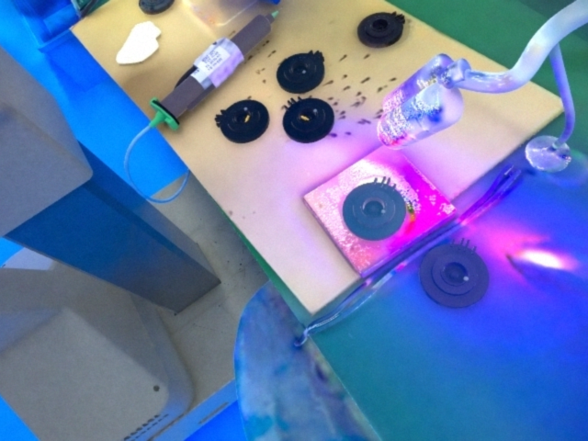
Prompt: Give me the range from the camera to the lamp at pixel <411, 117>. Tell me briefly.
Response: The lamp at pixel <411, 117> sits about 0.250 meters away.

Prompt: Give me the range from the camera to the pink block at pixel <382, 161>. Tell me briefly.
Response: The pink block at pixel <382, 161> sits about 0.368 meters away.

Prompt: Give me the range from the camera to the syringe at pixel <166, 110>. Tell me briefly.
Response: The syringe at pixel <166, 110> sits about 0.433 meters away.

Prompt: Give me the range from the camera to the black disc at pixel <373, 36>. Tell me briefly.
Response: The black disc at pixel <373, 36> sits about 0.441 meters away.

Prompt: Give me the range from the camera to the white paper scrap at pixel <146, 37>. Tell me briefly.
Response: The white paper scrap at pixel <146, 37> sits about 0.515 meters away.

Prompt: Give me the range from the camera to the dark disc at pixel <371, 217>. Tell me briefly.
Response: The dark disc at pixel <371, 217> sits about 0.335 meters away.

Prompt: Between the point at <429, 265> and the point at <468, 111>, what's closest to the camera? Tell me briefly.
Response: Pretty sure it's the point at <429, 265>.

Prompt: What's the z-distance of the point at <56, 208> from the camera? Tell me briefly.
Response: The camera is 0.490 meters from the point at <56, 208>.

